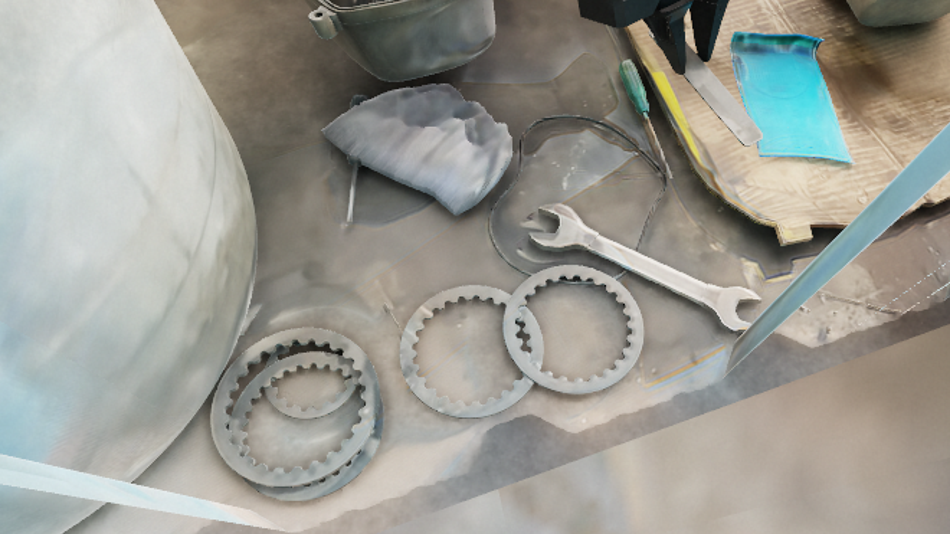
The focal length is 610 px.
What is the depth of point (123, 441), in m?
0.393
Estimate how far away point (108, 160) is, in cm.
30.8
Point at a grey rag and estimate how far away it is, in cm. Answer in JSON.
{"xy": [439, 140], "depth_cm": 54.6}
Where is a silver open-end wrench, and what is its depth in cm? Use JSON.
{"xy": [717, 305], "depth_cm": 52.4}
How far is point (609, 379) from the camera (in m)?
0.497
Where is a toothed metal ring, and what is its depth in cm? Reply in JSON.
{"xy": [503, 298], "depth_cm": 52.5}
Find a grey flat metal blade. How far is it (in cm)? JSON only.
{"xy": [727, 108], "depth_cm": 54.6}
